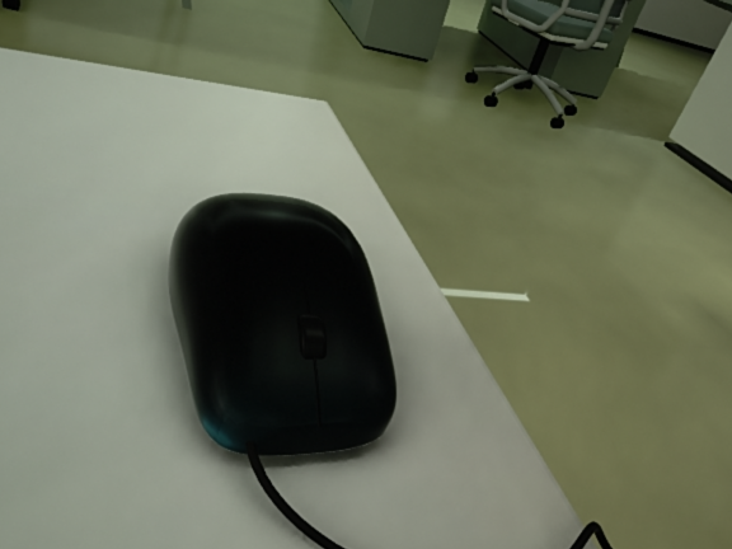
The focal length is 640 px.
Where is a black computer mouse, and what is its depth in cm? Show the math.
Pixel: (313, 296)
Opposite edges: (179, 346), (378, 299)
Apparent span = sqrt((378 - 179)**2 + (346 - 299)**2) = 204 px
Actual span ~ 5.8 cm
Depth = focal length * actual span / apparent span = 640 * 5.8 / 204 = 18.2 cm
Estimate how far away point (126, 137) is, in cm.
29.1
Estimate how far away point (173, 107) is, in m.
0.332
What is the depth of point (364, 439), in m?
0.173
